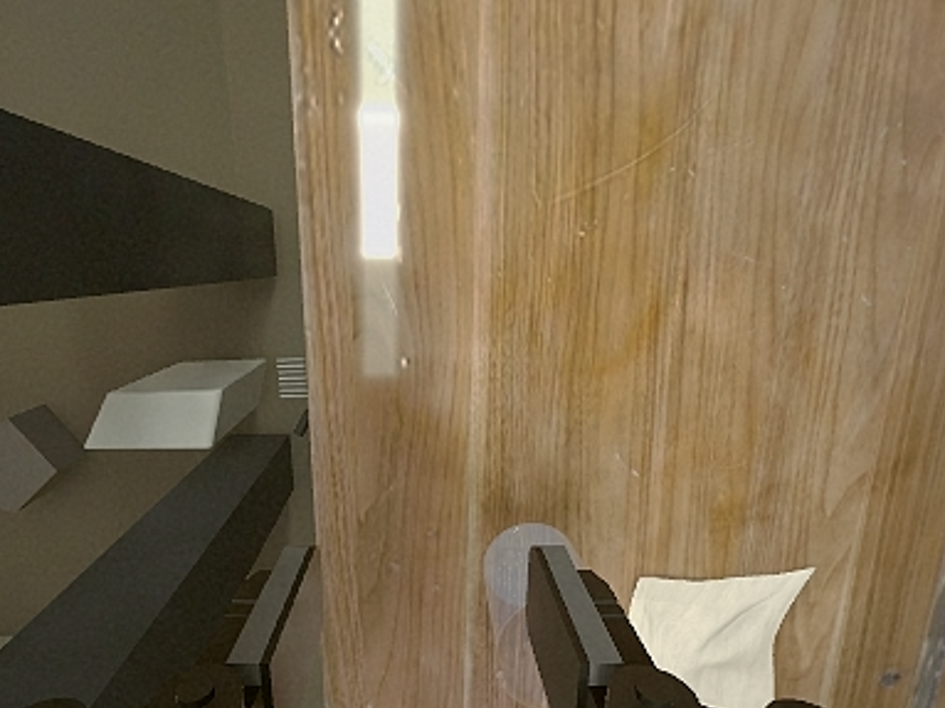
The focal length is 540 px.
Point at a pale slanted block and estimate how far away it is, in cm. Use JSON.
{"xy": [186, 398], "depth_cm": 93.1}
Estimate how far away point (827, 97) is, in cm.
32.0
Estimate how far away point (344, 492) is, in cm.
37.6
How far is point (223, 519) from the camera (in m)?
0.848
